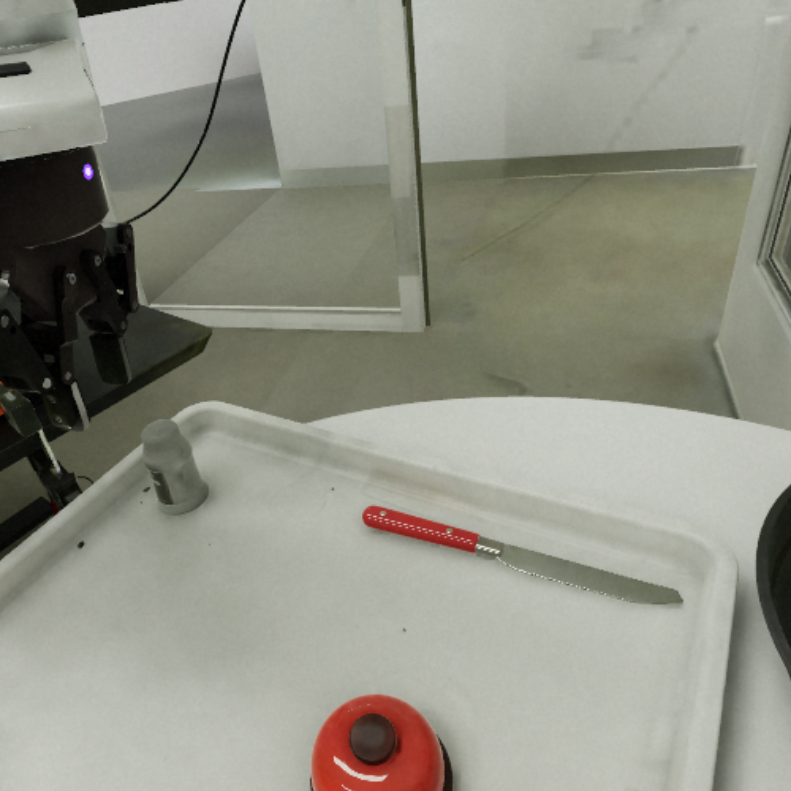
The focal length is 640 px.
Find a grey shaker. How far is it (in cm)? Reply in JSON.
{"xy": [174, 467], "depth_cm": 49.2}
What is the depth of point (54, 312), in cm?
36.2
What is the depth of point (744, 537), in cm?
42.9
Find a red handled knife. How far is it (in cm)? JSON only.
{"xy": [625, 589], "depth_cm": 39.8}
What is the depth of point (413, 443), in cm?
55.7
